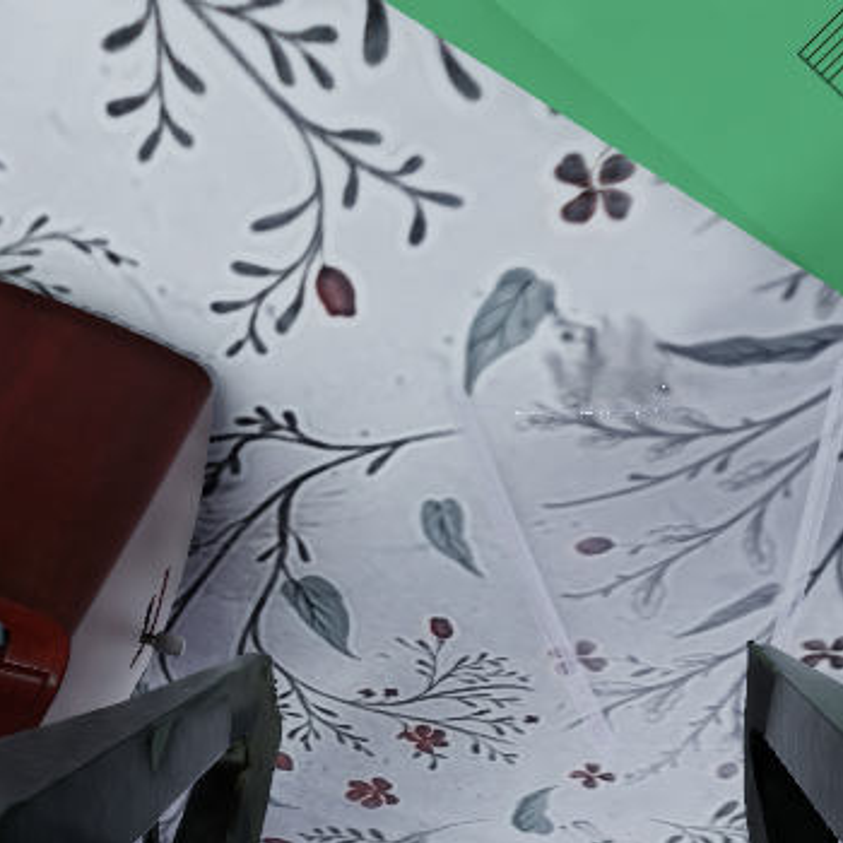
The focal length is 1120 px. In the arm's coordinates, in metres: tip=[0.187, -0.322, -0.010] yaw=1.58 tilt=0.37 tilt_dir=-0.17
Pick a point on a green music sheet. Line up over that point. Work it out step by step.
Green music sheet: pixel (504, 51)
Where the gripper would land: (542, 351)
Error right in the picture ≈ -0.005 m
Error up in the picture ≈ 0.060 m
Picture right, in the arm's axes = (cos(yaw), sin(yaw)) = (cos(1.58), sin(1.58)) = (-0.009, 1.000)
Picture up, in the arm's axes = (-sin(yaw), cos(yaw)) = (-1.000, -0.009)
Move = error right · picture right + error up · picture up = -0.005 · (-0.009, 1.000) + 0.060 · (-1.000, -0.009) = (-0.060, -0.006) m
Goal = tip + move = (0.187, -0.322) + (-0.060, -0.006) = (0.127, -0.328) m
Length of the move = √((-0.060)² + (-0.006)²) = 0.060 m
Lined up to begin with (within 0.02 m)? 0.060 ≥ 0.02, so no
